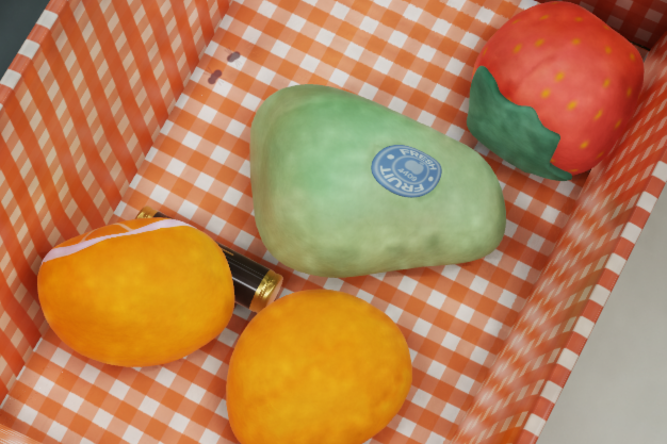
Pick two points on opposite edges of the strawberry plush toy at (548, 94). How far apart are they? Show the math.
Actual size ≈ 5.3 cm
Endpoints: (505, 160), (599, 19)
Size in pixels = √((599 − 505)² + (160 − 19)²) = 169 px
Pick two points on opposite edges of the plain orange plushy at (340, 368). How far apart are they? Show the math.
Actual size ≈ 5.7 cm
Endpoints: (225, 397), (409, 351)
Size in pixels = √((409 − 225)² + (397 − 351)²) = 190 px
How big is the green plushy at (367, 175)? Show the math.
Actual size ≈ 7.3 cm
Endpoints: (251, 188), (487, 163)
Size in pixels = √((487 − 251)² + (188 − 163)²) = 237 px
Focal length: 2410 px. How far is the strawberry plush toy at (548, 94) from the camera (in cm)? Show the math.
Depth = focal length × actual size / size in pixels = 2410 × 5.3 / 169 = 75.6 cm
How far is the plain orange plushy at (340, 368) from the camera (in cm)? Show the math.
Depth = focal length × actual size / size in pixels = 2410 × 5.7 / 190 = 72.3 cm
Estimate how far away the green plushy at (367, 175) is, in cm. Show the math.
Depth = focal length × actual size / size in pixels = 2410 × 7.3 / 237 = 74.2 cm
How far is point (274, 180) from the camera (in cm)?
71.8
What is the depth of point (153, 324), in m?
0.71
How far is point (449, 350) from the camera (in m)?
0.75
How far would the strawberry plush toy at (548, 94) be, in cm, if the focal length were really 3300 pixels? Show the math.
Depth = focal length × actual size / size in pixels = 3300 × 5.3 / 169 = 103.5 cm
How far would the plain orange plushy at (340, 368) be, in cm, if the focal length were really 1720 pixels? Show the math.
Depth = focal length × actual size / size in pixels = 1720 × 5.7 / 190 = 51.6 cm
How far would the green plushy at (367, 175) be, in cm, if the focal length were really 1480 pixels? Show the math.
Depth = focal length × actual size / size in pixels = 1480 × 7.3 / 237 = 45.6 cm
